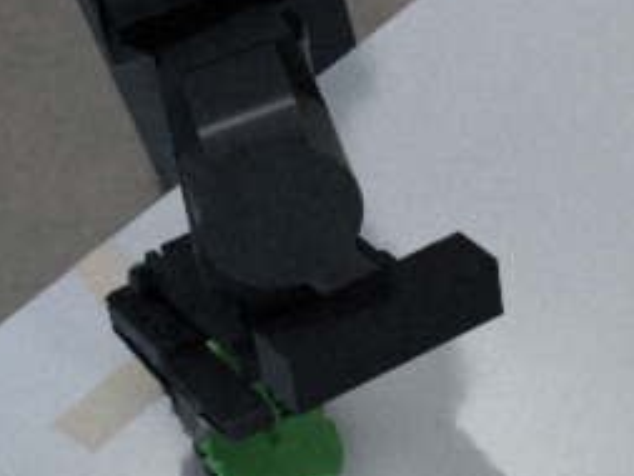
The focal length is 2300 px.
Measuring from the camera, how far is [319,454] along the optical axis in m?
0.986

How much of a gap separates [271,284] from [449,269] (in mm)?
72

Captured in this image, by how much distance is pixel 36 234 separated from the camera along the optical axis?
1924 mm

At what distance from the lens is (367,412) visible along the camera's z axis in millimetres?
1022

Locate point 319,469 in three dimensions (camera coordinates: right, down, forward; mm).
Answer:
(1, 99, 983)

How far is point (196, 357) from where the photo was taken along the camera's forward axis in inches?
35.66

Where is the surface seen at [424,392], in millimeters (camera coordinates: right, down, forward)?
(48, 69, 1022)

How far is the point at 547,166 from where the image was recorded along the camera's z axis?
1.060m

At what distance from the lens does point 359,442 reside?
3.336ft

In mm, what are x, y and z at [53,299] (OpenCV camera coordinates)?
(-121, 28, 1068)

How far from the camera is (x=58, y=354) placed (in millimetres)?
1056

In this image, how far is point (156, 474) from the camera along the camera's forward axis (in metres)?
1.024

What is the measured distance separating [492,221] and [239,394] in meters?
0.214

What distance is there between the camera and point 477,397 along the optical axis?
101.8cm
